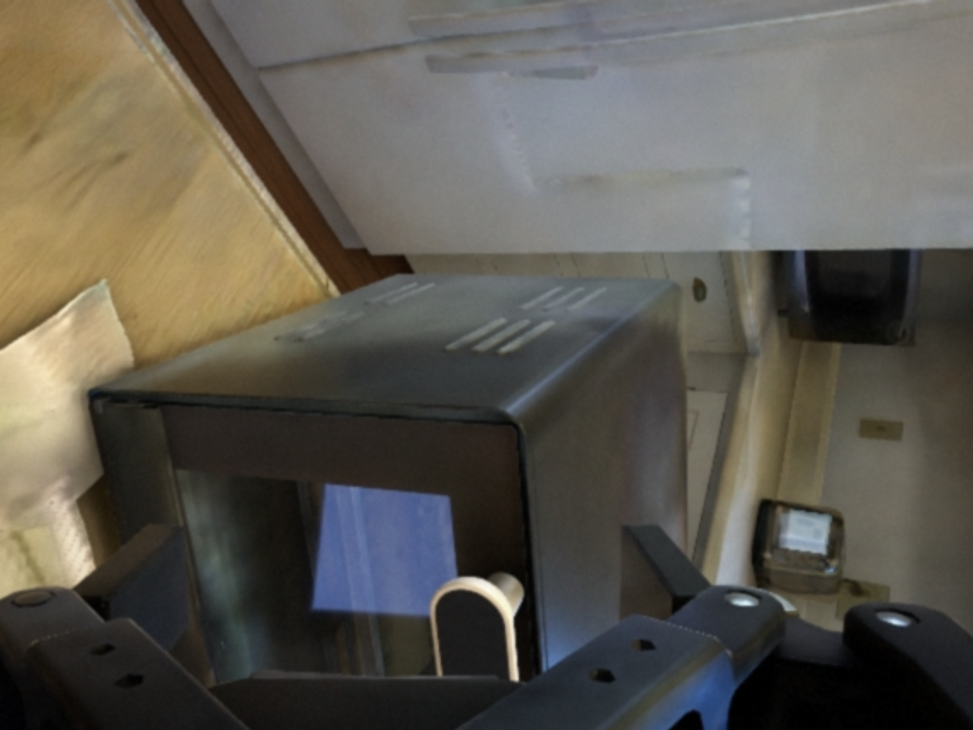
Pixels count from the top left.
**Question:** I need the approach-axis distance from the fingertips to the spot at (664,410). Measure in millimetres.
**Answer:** Looks like 227 millimeters.

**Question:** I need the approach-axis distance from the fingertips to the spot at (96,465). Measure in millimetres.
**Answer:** Looks like 162 millimeters.

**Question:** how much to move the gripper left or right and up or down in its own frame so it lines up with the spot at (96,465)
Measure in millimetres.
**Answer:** Go 138 millimeters left and 21 millimeters down.

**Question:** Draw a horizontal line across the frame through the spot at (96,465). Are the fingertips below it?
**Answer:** Yes.

